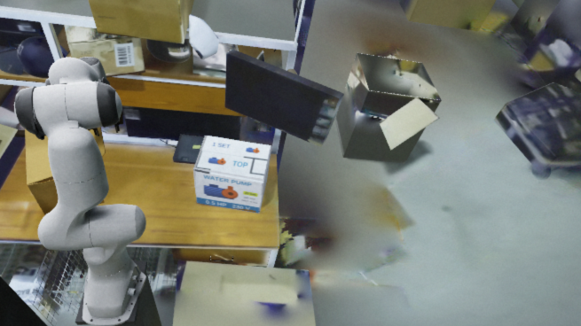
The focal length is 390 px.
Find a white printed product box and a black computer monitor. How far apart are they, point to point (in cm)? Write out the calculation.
White printed product box: pixel (225, 176), depth ≈ 155.3 cm
Black computer monitor: pixel (305, 120), depth ≈ 146.8 cm
Gap in the image plane ≈ 38.5 cm
Depth gap = 155.3 - 146.8 = 8.5 cm
Total distance = √(gap in the image plane² + depth gap²) = √(38.5² + 8.5²) = 39.4 cm
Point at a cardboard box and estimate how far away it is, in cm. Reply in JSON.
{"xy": [277, 302], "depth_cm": 166.5}
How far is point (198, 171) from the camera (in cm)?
154.3
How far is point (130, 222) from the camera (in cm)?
101.9
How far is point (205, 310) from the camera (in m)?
1.584
